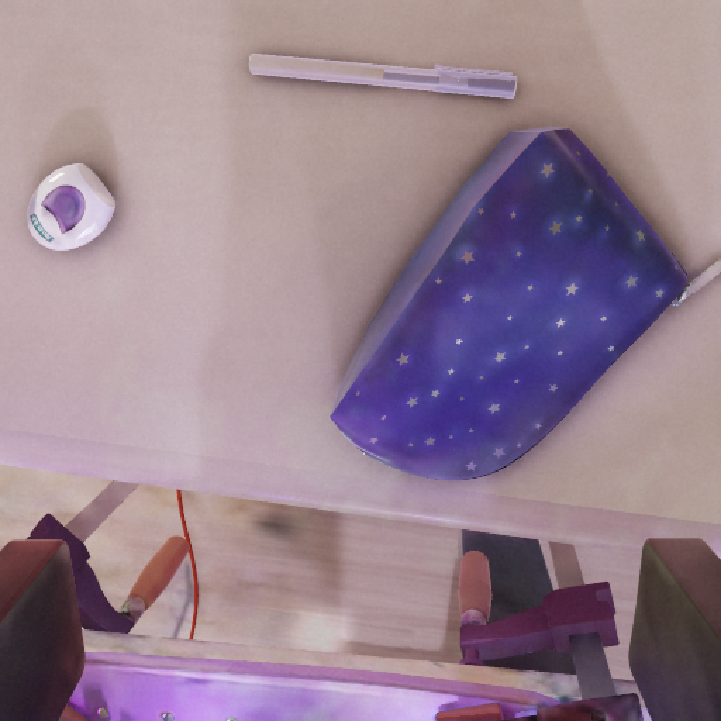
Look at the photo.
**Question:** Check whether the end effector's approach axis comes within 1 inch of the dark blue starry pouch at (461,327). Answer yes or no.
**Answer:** no

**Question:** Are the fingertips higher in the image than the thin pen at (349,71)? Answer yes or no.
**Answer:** no

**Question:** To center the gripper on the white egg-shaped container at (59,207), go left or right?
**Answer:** left

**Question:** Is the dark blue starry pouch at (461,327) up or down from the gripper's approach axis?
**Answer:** down

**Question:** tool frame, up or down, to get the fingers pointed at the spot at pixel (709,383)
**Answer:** down

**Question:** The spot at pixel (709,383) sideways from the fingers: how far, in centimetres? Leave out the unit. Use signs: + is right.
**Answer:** +19.4

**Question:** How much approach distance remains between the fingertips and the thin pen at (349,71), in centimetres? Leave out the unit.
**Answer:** 28.9

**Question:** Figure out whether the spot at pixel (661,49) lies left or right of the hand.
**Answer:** right

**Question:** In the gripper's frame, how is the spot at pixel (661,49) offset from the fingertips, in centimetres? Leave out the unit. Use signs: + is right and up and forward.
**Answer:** [+15.3, +11.2, +28.1]

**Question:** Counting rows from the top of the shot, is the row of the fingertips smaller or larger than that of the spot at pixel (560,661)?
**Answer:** smaller

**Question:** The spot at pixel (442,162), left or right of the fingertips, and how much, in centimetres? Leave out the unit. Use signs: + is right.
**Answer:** +4.5

